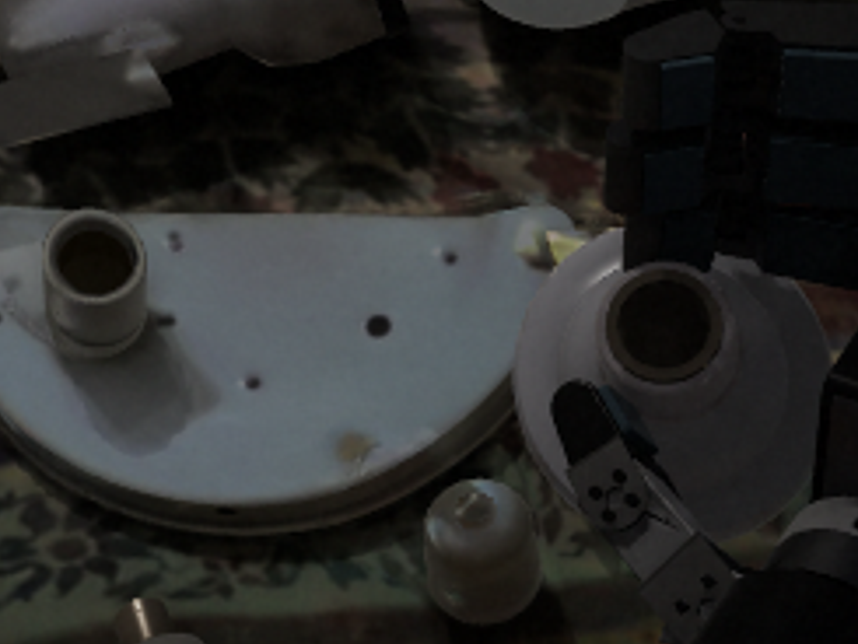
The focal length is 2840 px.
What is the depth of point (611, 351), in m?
0.812
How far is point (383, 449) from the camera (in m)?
1.085
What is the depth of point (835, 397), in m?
0.658
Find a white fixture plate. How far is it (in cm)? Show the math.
Position in the image: (197, 386)
Edges: (274, 214), (276, 538)
Size in the image = √((276 − 274)² + (538 − 214)²) = 324 px
Real size ≈ 13.1 cm
Depth = focal length × real size / size in the image = 2840 × 13.1 / 324 = 114.8 cm
